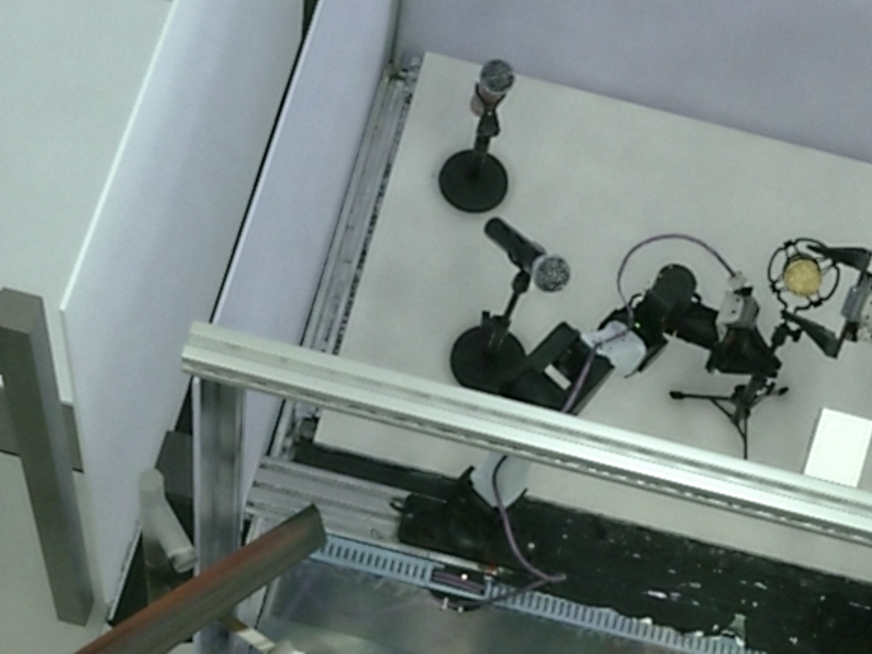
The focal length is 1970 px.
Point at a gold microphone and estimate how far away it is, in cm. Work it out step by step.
Pixel: (803, 280)
Edges: (784, 278), (822, 278)
Size in pixels = 822 - 784 = 38 px
Real size ≈ 5.0 cm
Distance from the camera = focal length * real size / size in pixels = 1970 * 5.0 / 38 = 259.2 cm
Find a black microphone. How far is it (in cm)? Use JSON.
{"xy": [556, 271], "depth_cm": 256.7}
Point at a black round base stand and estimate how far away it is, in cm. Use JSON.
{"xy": [471, 189], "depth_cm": 306.5}
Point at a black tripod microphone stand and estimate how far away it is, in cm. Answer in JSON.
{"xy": [741, 398], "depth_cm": 286.1}
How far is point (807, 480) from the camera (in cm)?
182.8
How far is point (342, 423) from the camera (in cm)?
286.8
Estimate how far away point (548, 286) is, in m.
2.571
